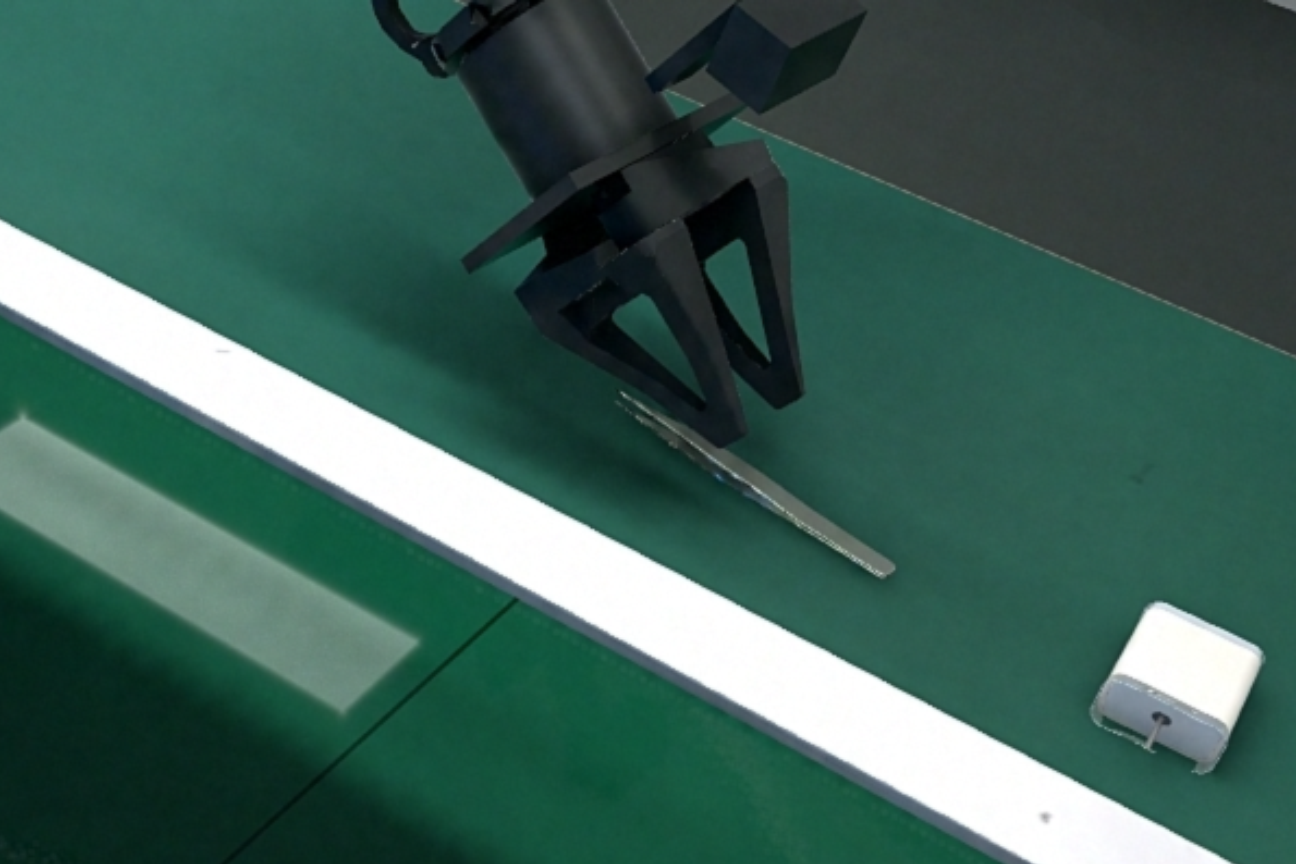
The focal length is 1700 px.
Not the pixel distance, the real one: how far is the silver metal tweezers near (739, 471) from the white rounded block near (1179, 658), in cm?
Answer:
16.2
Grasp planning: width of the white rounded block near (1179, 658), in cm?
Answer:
4.0
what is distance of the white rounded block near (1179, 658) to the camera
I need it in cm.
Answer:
54.7
